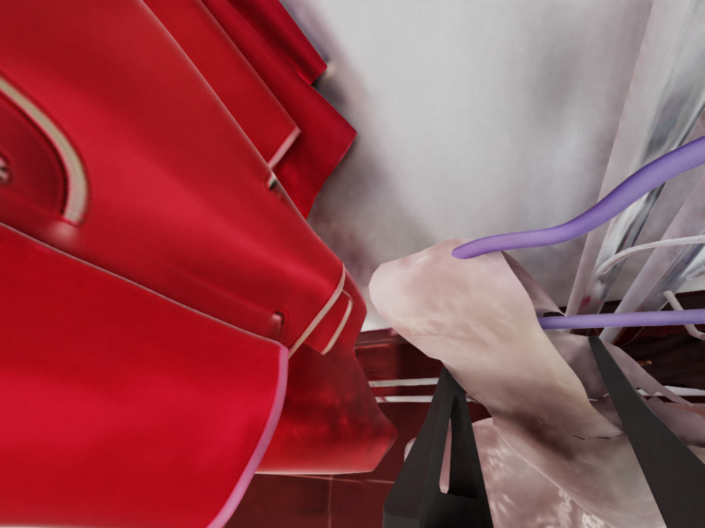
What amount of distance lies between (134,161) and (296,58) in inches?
7.86

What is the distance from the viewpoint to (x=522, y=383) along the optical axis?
12.7 cm

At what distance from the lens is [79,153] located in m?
0.154

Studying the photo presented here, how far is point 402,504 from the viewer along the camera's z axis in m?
0.124

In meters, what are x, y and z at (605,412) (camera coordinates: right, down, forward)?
(0.119, 0.070, 0.141)

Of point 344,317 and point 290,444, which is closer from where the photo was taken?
point 344,317

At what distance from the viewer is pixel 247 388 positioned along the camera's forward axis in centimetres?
17.7

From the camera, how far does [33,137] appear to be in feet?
0.456

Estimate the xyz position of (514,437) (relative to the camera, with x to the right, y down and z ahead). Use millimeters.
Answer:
(103, 110, 191)

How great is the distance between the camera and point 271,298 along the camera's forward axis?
0.254 m

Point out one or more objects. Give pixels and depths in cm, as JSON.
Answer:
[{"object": "purple hanger", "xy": [667, 163], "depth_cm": 6.4}]

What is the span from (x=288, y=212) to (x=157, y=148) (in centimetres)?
10.5

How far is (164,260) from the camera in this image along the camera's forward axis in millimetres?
190

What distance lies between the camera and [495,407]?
0.163 m

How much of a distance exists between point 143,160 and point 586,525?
1.453 ft

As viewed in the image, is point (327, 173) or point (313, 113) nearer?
point (313, 113)

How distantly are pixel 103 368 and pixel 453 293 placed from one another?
0.466 feet

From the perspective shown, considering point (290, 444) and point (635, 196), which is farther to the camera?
point (290, 444)
